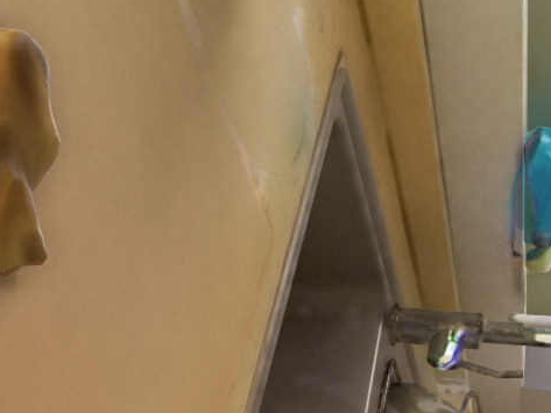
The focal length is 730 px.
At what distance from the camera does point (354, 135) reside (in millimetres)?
673

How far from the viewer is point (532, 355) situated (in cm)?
128.7

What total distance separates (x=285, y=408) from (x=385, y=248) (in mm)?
211

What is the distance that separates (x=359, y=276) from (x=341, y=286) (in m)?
0.03

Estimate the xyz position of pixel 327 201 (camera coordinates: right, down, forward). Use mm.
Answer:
(53, -5, 741)

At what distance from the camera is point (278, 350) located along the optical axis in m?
0.86

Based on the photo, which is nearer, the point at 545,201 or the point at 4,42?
the point at 4,42

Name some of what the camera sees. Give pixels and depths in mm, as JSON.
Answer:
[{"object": "blue package", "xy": [544, 185], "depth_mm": 809}, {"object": "steel tap", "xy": [454, 337], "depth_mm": 817}]

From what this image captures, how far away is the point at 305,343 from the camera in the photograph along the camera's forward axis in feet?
2.82

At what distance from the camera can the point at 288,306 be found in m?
0.89

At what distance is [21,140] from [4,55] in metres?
0.03

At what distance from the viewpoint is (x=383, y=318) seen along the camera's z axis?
860 mm

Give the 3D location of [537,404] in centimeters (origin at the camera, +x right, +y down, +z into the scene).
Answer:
(45.9, 34.7, 129.2)

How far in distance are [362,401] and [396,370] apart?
0.367 feet

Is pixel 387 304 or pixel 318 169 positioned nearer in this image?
pixel 318 169

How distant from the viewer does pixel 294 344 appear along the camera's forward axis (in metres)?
0.86

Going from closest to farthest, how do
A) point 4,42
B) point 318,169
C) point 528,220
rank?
1. point 4,42
2. point 318,169
3. point 528,220

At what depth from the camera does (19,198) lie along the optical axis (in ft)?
0.71
